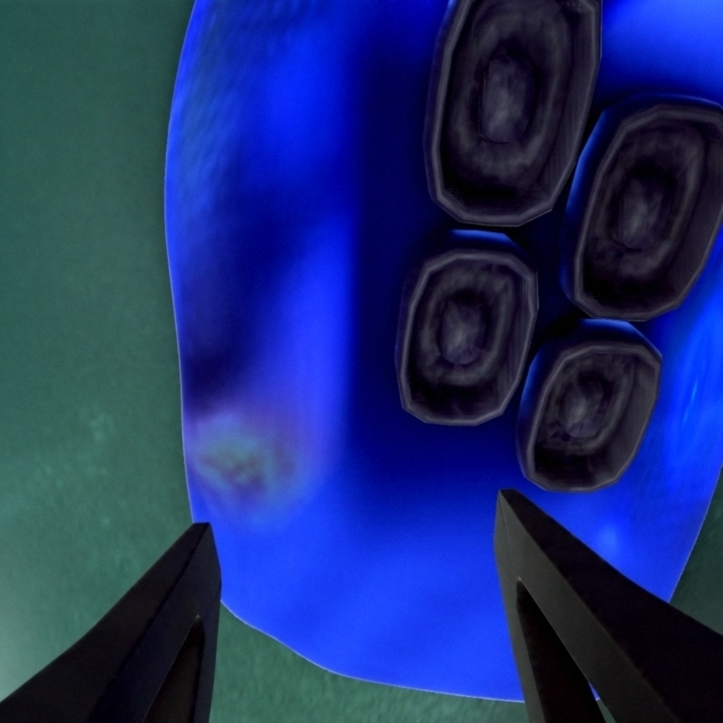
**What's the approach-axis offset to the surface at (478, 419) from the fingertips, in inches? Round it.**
About 2 inches

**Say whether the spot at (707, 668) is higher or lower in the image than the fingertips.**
Lower

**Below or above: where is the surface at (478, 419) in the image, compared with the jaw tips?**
Above

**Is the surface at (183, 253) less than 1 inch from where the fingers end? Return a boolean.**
False

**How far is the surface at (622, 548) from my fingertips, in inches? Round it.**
About 5 inches

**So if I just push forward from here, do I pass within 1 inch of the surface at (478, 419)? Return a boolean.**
False

